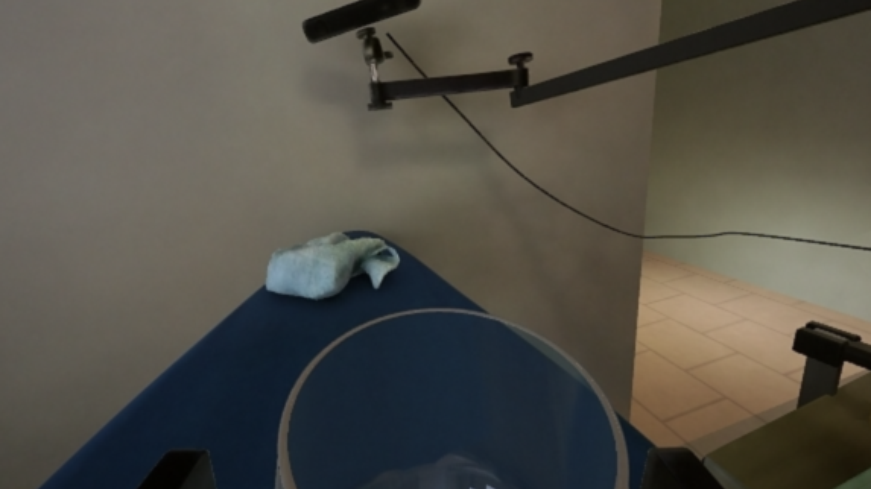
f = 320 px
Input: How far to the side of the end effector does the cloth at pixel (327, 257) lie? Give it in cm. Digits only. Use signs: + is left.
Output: 9.8
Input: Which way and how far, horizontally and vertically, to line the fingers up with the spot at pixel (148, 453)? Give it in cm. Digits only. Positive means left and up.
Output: [15.5, -10.6]
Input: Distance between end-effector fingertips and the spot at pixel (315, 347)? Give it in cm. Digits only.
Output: 21.6
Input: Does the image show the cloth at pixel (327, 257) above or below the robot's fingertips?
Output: Above.
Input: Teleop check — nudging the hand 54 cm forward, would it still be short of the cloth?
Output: No.
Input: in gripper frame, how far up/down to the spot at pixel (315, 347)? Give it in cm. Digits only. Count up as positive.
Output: -10.2
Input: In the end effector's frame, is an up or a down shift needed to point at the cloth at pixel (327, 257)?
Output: down
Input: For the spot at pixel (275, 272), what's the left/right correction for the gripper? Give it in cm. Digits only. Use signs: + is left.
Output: 15.7
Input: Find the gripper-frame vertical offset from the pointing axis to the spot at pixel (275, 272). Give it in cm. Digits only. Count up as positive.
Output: -7.5
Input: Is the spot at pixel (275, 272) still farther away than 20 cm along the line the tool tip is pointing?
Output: Yes.
